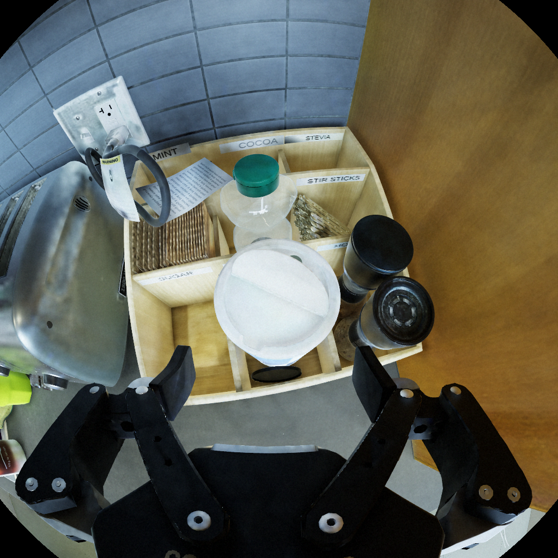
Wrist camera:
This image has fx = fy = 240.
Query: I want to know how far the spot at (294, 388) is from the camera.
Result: 21.6 cm.
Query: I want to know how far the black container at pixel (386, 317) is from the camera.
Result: 17.9 cm.
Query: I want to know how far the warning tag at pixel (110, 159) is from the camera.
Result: 16.3 cm.
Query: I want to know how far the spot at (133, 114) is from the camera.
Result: 21.9 cm.
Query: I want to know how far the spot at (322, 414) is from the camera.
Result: 27.9 cm.
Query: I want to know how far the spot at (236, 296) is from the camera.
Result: 14.8 cm.
